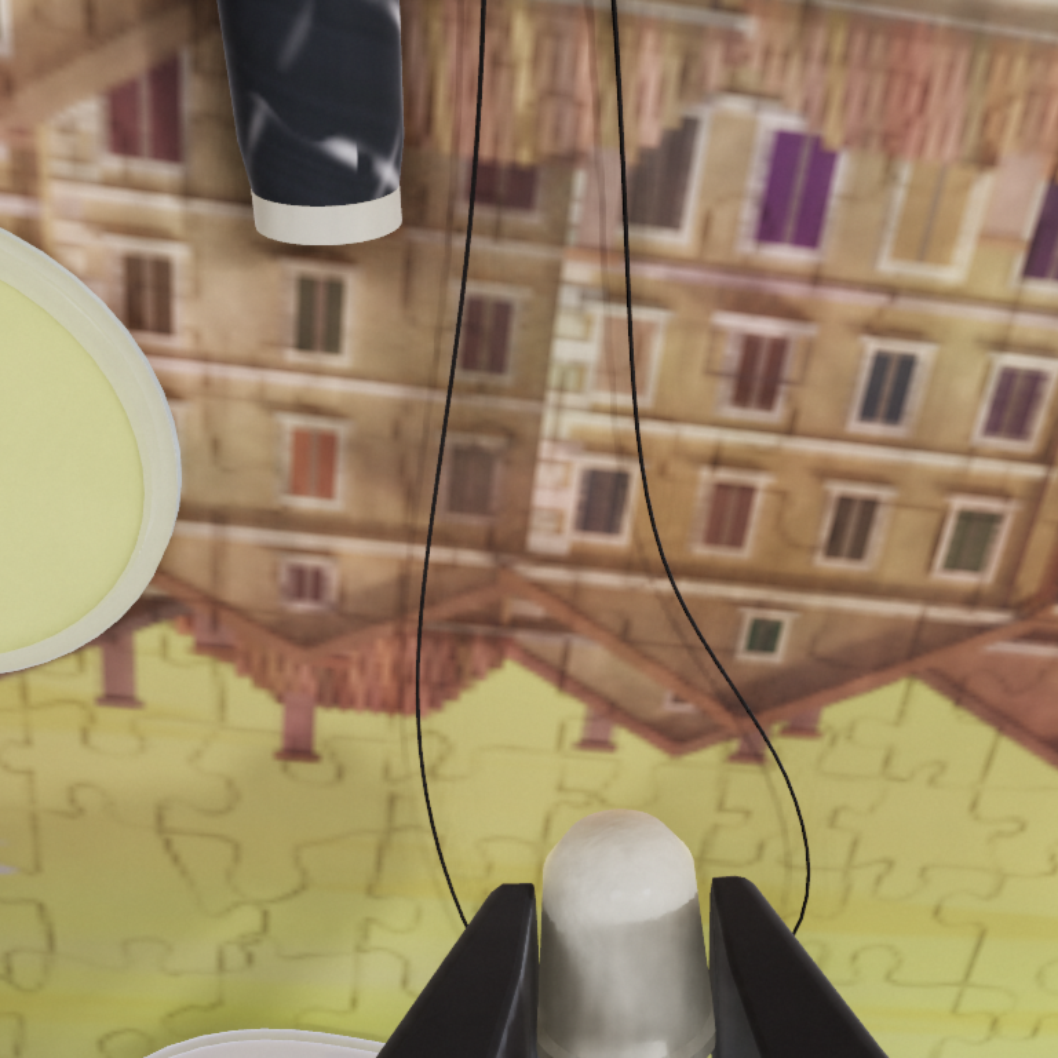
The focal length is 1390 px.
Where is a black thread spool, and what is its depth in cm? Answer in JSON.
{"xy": [328, 55], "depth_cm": 10.1}
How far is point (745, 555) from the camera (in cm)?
14.0
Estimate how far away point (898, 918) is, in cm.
16.6
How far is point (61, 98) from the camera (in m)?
0.114
